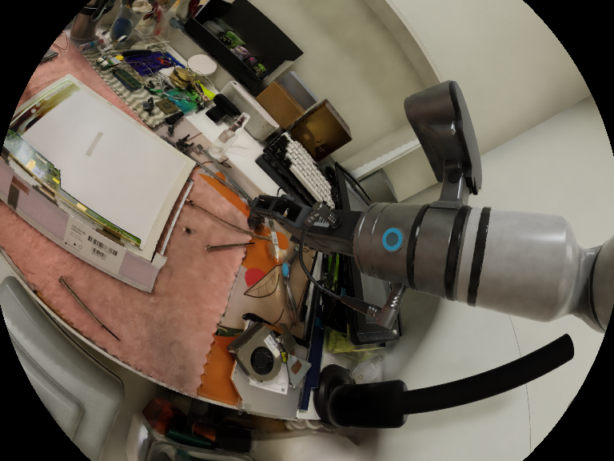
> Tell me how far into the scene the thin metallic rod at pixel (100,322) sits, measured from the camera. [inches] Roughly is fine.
Roughly 5 inches.
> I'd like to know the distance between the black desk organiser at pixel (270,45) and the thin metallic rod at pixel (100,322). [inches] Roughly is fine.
~30 inches
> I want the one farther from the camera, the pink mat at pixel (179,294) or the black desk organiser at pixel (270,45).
The black desk organiser is further.
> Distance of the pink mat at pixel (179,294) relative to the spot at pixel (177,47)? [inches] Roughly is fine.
About 26 inches, straight-line.
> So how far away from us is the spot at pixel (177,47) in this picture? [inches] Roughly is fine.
Depth: 15 inches.
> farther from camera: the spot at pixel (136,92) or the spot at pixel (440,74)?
The spot at pixel (440,74) is farther.
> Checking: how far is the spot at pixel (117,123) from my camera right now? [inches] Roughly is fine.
Roughly 8 inches from the viewpoint.
